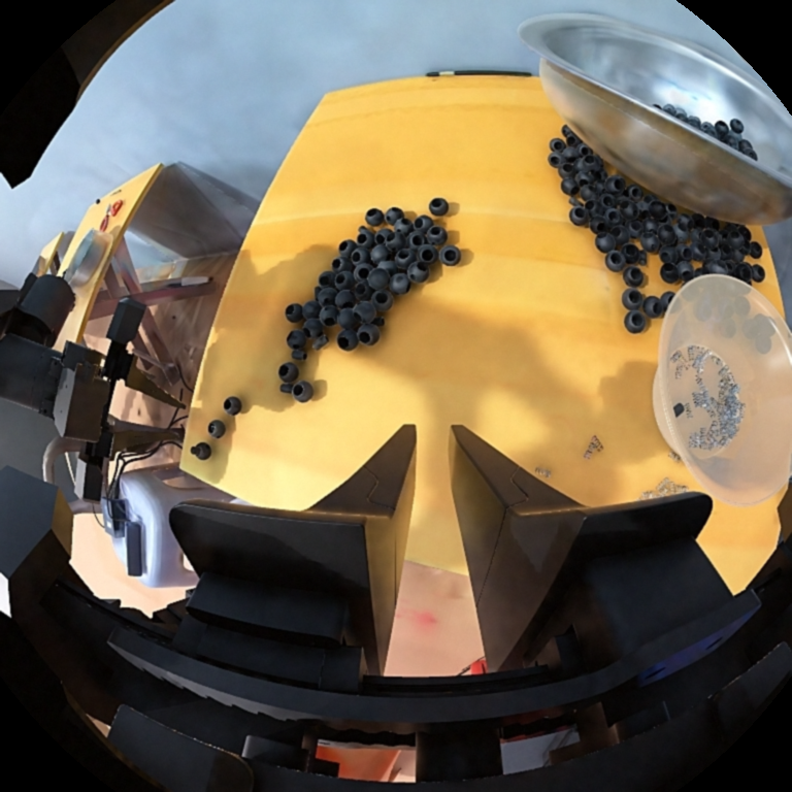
Is the translucent plastic bowl at (x=743, y=342) sitting left or right of the fingertips? Right.
Is the surface at (x=621, y=156) sitting left or right of the fingertips? Right.
Is the surface at (x=241, y=296) sitting left or right of the fingertips? Left.
Along the gripper's axis, how far is the surface at (x=422, y=290) ahead of the jaws in centimetres? Roughly is fine. Something like 18 centimeters.
how far ahead along the gripper direction is the translucent plastic bowl at (x=743, y=342)
Measure in centimetres. Roughly is fine. Estimated 7 centimeters.
For pointing straight at the translucent plastic bowl at (x=743, y=342), is the needed shift up or down in the camera frame? In the picture, up.
